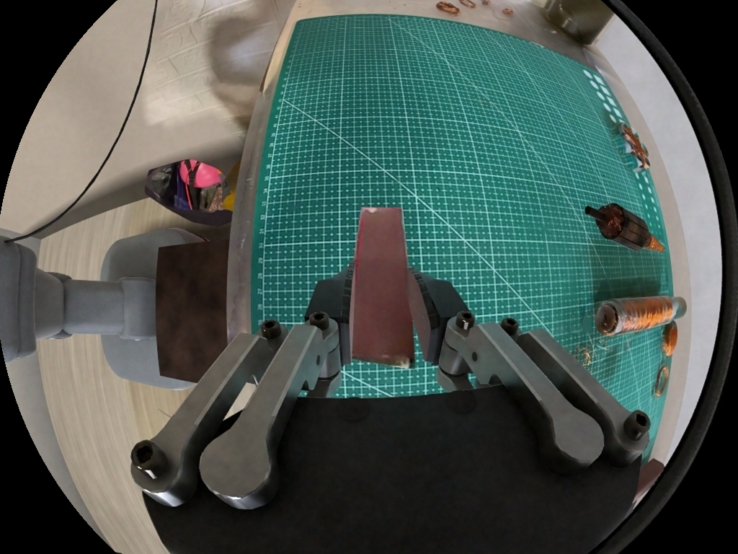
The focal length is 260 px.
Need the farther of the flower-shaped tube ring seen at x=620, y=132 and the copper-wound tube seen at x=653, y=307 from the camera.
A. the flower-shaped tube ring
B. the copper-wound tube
A
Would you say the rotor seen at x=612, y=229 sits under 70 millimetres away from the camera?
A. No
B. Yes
A
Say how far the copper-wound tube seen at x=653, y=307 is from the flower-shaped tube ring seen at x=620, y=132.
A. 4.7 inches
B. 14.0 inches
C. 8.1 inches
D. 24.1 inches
C
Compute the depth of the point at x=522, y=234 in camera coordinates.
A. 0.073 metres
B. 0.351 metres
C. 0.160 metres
C
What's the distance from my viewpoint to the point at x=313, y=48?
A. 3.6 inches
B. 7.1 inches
B
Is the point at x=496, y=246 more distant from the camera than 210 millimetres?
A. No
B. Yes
A
